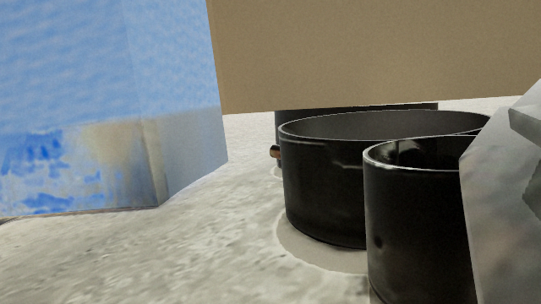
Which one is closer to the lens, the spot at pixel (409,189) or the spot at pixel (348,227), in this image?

spot at pixel (409,189)

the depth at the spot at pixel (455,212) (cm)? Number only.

28

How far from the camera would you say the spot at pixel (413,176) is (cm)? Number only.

29

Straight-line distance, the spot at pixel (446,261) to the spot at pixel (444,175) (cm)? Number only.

7

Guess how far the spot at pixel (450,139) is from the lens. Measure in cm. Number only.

41

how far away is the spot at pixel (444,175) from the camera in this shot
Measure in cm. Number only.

28

